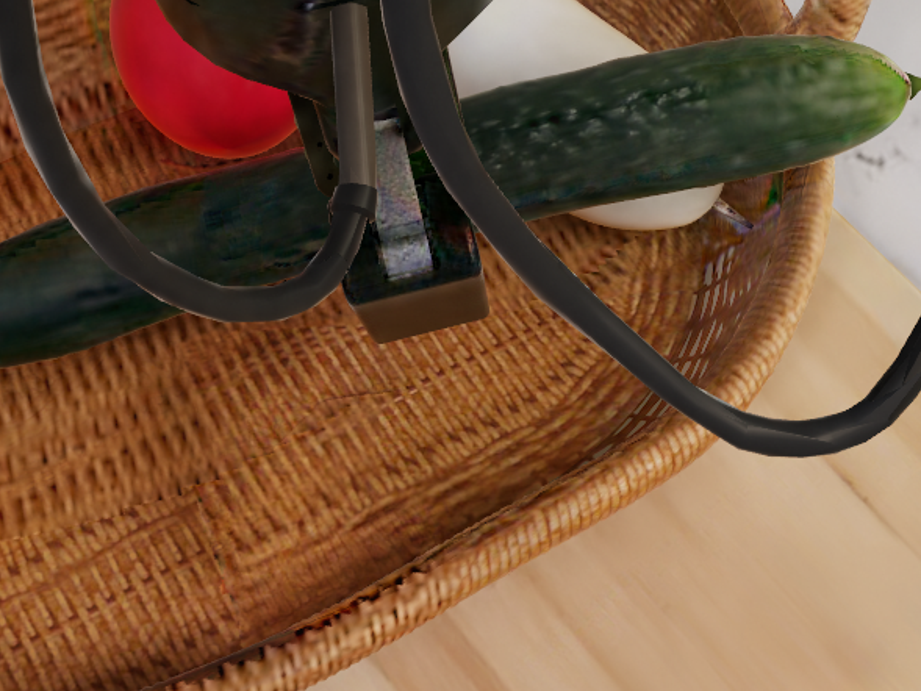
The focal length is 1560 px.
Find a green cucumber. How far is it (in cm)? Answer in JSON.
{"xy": [688, 108], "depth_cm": 42.5}
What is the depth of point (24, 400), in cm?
44.8
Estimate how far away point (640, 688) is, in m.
0.44
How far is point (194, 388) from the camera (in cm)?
45.6
